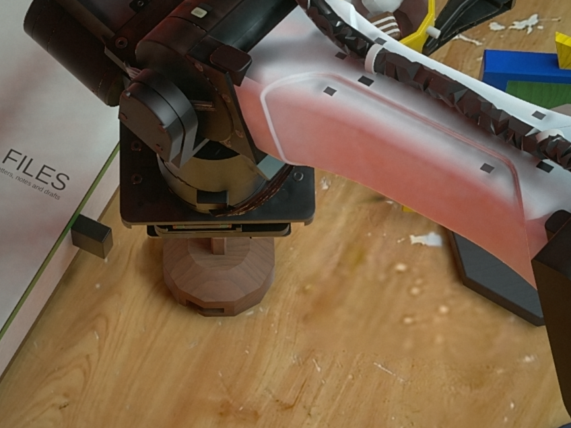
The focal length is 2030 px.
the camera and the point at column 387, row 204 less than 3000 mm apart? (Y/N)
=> Y.
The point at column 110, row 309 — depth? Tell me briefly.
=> The depth is 1226 mm.
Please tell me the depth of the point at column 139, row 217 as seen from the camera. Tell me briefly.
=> I'd say 1056 mm.
